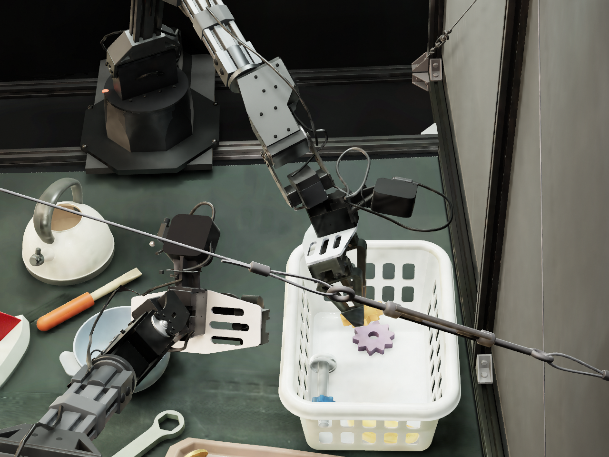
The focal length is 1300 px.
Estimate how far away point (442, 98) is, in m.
1.995
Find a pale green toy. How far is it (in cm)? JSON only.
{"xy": [141, 442], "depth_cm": 154.5}
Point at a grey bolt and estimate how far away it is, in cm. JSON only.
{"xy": [328, 362], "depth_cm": 160.9}
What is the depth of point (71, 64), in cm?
206.2
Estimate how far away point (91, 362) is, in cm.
113.8
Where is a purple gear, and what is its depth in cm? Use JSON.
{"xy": [386, 334], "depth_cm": 165.4}
